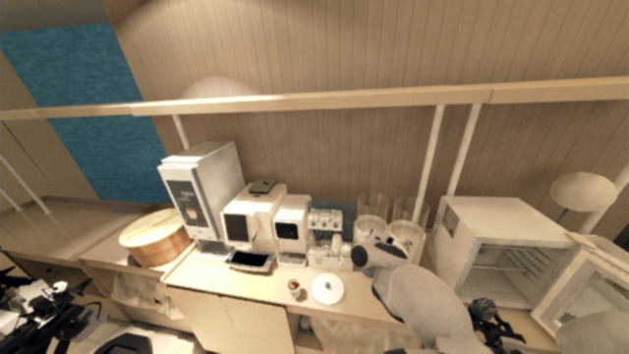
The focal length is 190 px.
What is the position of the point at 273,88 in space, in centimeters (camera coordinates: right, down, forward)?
(-25.7, -56.1, 120.2)

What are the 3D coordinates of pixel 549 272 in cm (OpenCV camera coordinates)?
(102.4, 41.7, 82.8)

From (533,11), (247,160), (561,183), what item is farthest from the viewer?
(247,160)

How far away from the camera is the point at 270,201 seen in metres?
1.228

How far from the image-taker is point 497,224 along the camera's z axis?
2.772 feet

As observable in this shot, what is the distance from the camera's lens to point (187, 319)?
1.372 m

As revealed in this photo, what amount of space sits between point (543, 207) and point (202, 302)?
2.250 metres

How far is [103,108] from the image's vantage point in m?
1.111

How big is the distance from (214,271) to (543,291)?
174.0 centimetres

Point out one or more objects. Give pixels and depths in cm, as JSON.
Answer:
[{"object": "counter door", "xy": [197, 307], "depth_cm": 125.7}, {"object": "coffee machine drip tray", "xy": [253, 264], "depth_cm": 120.9}, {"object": "white organizer box", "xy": [335, 263], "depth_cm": 117.6}]

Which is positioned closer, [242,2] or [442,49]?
[442,49]

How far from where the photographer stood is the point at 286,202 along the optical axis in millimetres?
1294

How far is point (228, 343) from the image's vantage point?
4.687ft

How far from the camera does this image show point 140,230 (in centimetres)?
127.3

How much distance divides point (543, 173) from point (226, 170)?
196.0cm

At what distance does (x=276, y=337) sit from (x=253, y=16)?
1.941m

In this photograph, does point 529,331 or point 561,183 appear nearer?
point 529,331

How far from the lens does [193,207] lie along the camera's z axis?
3.739ft
